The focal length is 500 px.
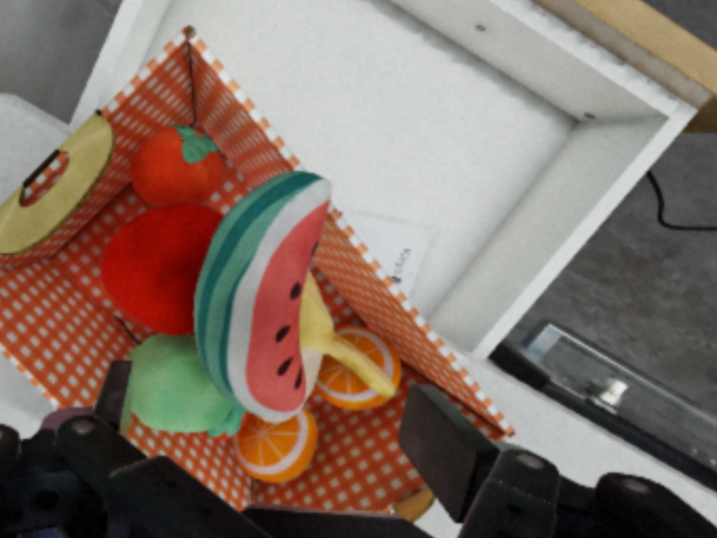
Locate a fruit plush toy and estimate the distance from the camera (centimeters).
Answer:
[176, 171], 25.6 centimeters

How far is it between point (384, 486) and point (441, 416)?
18.0 cm

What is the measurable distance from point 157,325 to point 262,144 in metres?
0.111

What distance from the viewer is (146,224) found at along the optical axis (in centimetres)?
24.5

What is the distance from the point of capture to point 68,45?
55.0cm

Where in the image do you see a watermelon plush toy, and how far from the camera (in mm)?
(241,298), 209 mm

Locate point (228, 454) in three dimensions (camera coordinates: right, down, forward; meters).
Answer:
(-0.098, 0.134, 0.347)

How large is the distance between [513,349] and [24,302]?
539 mm

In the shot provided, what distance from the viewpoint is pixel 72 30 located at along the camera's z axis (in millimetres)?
543

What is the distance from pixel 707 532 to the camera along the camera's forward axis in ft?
0.391

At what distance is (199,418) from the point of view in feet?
0.875

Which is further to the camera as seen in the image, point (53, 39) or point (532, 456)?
point (53, 39)

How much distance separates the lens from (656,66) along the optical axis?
0.432 meters

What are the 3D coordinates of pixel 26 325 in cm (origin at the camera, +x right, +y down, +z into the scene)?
(-18.7, 3.1, 23.7)

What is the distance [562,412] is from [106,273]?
341mm

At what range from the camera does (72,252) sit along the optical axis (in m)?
0.299

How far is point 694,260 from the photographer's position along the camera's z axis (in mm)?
1525
